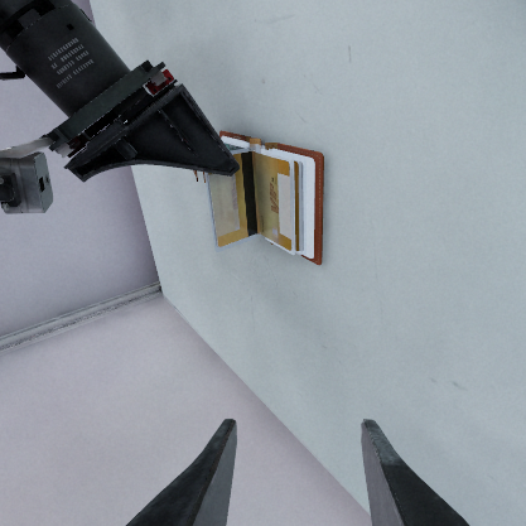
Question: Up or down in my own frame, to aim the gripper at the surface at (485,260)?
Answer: Up

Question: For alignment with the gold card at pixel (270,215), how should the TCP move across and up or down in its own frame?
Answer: Left 29 millimeters and up 114 millimeters

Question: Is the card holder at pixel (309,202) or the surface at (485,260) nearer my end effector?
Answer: The surface at (485,260)

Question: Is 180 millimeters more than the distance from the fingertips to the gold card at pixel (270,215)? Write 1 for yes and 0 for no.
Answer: 0

